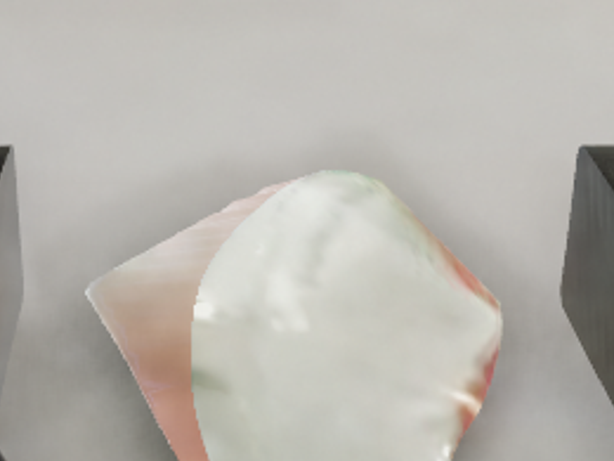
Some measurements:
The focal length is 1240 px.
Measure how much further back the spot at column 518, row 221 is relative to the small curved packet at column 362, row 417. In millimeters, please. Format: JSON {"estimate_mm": 39}
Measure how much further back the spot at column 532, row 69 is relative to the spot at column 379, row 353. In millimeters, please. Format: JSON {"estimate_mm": 57}
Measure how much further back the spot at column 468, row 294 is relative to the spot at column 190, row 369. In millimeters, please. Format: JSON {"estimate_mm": 24}
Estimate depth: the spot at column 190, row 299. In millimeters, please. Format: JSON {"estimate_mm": 140}
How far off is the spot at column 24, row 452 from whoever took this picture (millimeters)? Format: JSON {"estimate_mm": 150}
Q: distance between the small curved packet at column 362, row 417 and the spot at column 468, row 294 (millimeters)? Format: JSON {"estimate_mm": 26}
